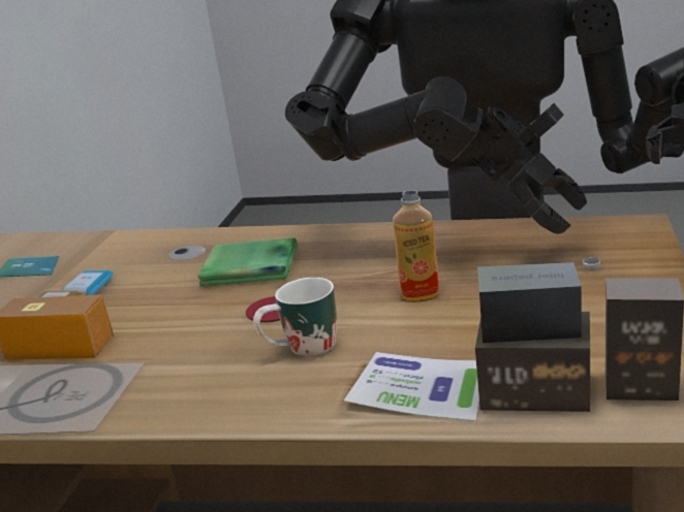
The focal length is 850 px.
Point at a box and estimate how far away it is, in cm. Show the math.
Position in the image: (548, 384)
Opposite edges: (476, 361), (589, 361)
Apparent span = 589 − 476 = 113 px
True span ≈ 14.8 cm
Depth = focal length × true span / apparent span = 850 × 14.8 / 113 = 111.3 cm
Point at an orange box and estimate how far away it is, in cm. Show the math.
Position in the image: (39, 330)
Opposite edges: (50, 296), (53, 359)
Apparent span = √((53 − 50)² + (359 − 296)²) = 63 px
True span ≈ 10.4 cm
Depth = focal length × true span / apparent span = 850 × 10.4 / 63 = 140.3 cm
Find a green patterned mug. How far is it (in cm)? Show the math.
Position in the image: (311, 329)
Opposite edges: (254, 316), (336, 316)
Apparent span = 336 − 254 = 82 px
True span ≈ 12.4 cm
Depth = focal length × true span / apparent span = 850 × 12.4 / 82 = 128.5 cm
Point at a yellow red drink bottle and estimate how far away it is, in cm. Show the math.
Position in the image: (424, 274)
Opposite edges: (409, 190), (420, 299)
Apparent span = √((420 − 409)² + (299 − 190)²) = 110 px
True span ≈ 18.7 cm
Depth = focal length × true span / apparent span = 850 × 18.7 / 110 = 144.5 cm
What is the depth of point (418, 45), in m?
1.666
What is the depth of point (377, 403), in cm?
116.7
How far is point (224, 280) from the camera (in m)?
1.556
